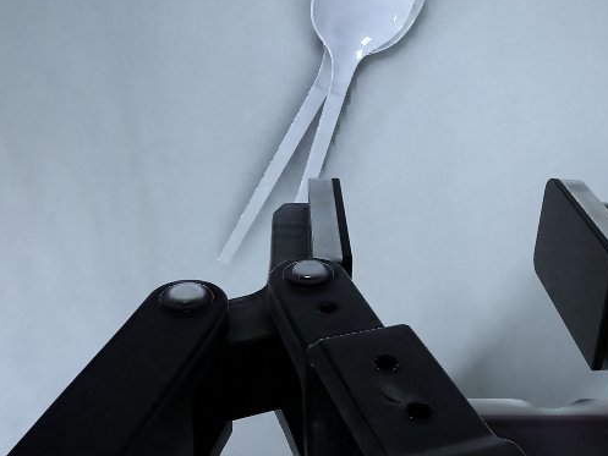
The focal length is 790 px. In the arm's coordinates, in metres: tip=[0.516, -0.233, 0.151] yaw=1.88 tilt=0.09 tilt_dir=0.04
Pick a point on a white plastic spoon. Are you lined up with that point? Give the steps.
White plastic spoon: at (326, 70)
Going straight down, the gripper lands at: (377, 15)
Gap right in the image ≈ -0.019 m
Gap up in the image ≈ -0.019 m
Image right, in the arm's axes = (cos(yaw), sin(yaw)) = (cos(1.88), sin(1.88)) = (-0.304, 0.953)
Image up, in the arm's axes = (-sin(yaw), cos(yaw)) = (-0.953, -0.304)
Move = gap right · image right + gap up · image up = -0.019 · (-0.304, 0.953) + (-0.019) · (-0.953, -0.304) = (0.024, -0.012) m
Goal = tip + move = (0.516, -0.233) + (0.024, -0.012) = (0.540, -0.245) m
Length of the move = √(0.024² + (-0.012)²) = 0.027 m
Lined up (within 0.02 m)? 0.027 ≥ 0.02, so no
